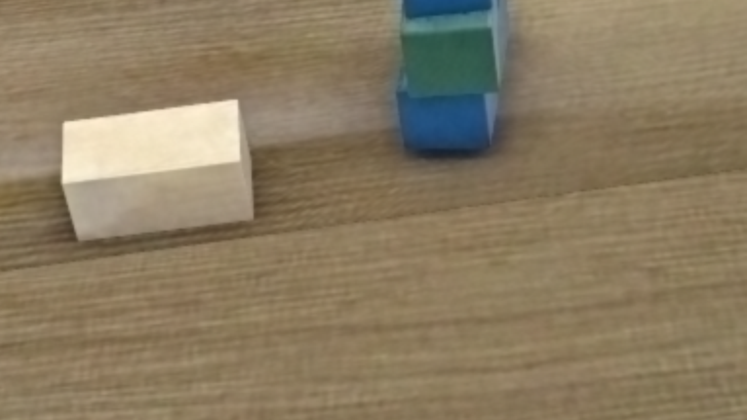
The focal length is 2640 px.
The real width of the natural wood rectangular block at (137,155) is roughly 41 millimetres.
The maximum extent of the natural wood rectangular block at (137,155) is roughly 64 millimetres.
